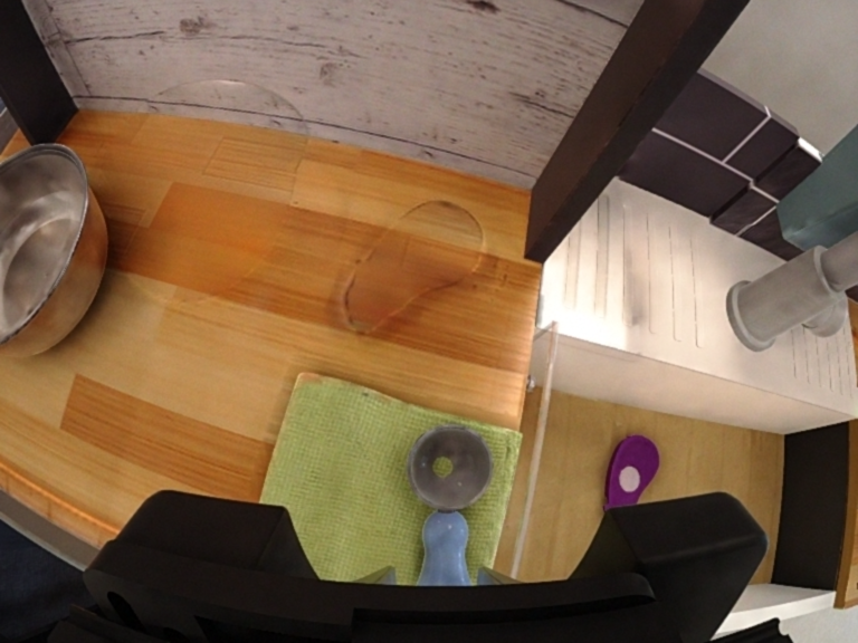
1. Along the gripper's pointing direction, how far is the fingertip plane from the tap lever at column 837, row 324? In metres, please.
Moving straight along its axis, the tool tip reaches the level of the tap lever at column 837, row 324 after 0.082 metres.
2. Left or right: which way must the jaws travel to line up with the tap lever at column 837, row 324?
The tap lever at column 837, row 324 is positioned to the gripper's right.
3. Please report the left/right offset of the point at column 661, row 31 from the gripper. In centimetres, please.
The sideways correction needed to align the end effector with the point at column 661, row 31 is 7.1 centimetres right.
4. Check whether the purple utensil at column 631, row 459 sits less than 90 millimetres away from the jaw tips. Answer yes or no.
no
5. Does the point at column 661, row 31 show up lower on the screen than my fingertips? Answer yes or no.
No.
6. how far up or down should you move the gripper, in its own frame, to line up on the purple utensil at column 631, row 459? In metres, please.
The up/down offset of the purple utensil at column 631, row 459 from the tool axis, in the gripper's own frame, is 0.059 metres down.
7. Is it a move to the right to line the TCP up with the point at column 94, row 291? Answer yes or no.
no
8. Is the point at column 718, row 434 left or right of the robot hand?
To reach the point at column 718, row 434, the hand has to go right.
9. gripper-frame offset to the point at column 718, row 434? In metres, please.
In the end effector's own frame, reaching the point at column 718, row 434 takes a move of 0.248 metres right, 0.062 metres down and 0.173 metres forward.
